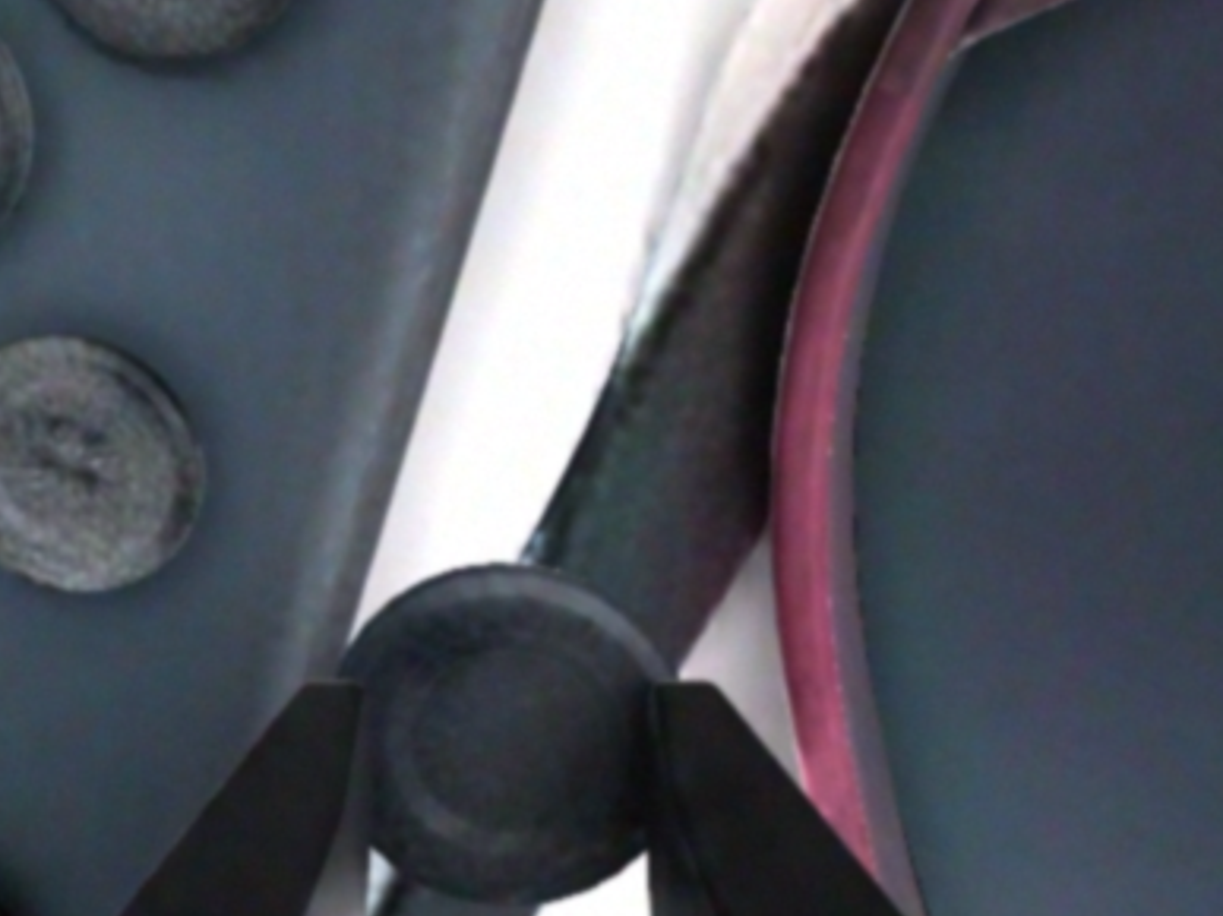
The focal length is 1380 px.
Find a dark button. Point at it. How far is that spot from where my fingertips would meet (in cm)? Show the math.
Where the fingertips would meet: pixel (493, 737), depth ≈ 9.4 cm
Dark button: pixel (510, 747), depth ≈ 9.5 cm
Forward = object depth - fingertip depth = 9.5 - 9.4 = 0.1 cm
Right of the fingertips ≈ 0.1 cm
Down from the fingertips ≈ 0.1 cm
Distance = √(forward² + right² + down²) = √(0.1² + 0.1² + 0.1²) = 0.2 cm
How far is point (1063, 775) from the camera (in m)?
0.147
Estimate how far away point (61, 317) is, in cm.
12.9
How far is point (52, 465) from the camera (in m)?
0.130
